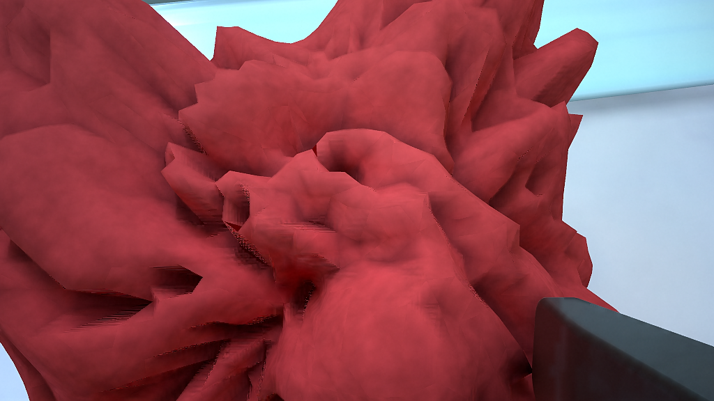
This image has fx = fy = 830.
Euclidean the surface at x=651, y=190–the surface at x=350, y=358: 150 millimeters
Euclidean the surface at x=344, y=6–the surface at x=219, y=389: 59 millimeters
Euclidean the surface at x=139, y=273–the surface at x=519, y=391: 46 millimeters
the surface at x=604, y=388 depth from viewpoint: 68 millimeters
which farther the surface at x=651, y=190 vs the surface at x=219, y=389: the surface at x=651, y=190
